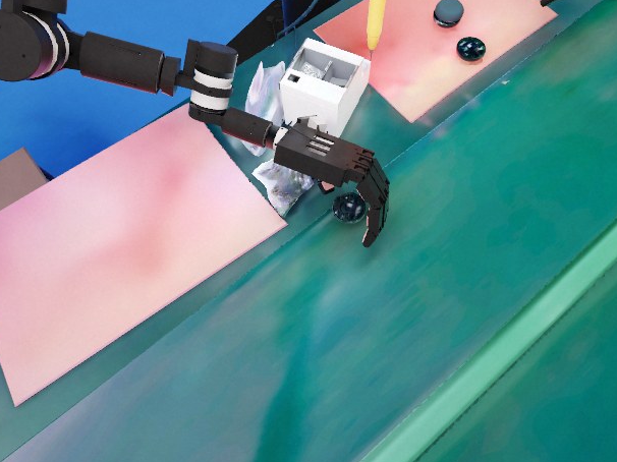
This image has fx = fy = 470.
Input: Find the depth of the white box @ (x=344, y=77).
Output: 1007 millimetres
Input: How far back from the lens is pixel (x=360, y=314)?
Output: 912 millimetres
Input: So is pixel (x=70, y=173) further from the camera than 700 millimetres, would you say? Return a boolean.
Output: true
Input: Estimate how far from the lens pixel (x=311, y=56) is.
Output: 996 millimetres
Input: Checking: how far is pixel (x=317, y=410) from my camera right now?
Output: 850 millimetres
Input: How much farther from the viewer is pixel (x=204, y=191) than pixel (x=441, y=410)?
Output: 180 millimetres
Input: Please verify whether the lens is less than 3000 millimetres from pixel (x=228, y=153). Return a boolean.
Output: true
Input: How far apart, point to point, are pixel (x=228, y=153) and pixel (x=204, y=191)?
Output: 110 millimetres
